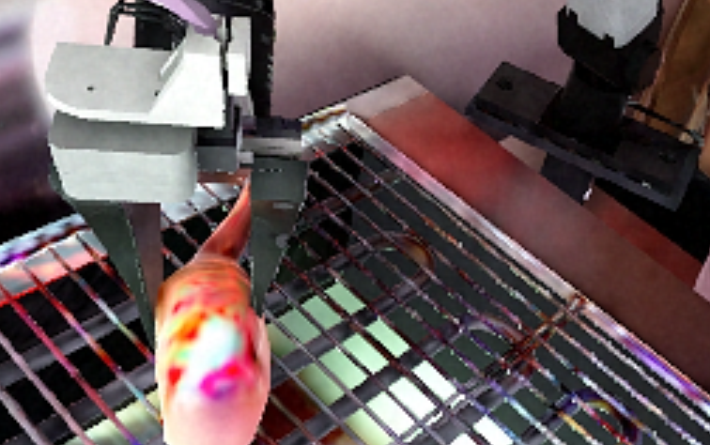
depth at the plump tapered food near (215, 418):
375 millimeters
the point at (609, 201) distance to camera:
921 millimeters
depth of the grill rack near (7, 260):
516 millimeters
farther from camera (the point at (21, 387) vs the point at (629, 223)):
The point at (629, 223)
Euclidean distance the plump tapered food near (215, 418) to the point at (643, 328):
297 millimeters
